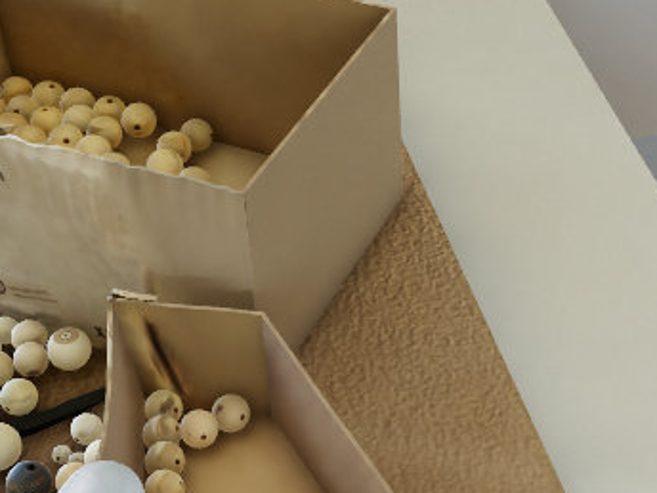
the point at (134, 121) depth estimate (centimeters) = 119.7
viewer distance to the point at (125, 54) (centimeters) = 119.4
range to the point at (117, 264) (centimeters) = 95.2
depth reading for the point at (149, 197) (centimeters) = 90.3
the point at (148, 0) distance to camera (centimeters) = 114.6
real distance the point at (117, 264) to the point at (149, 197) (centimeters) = 7.0
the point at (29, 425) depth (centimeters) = 95.2
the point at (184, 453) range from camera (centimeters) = 91.2
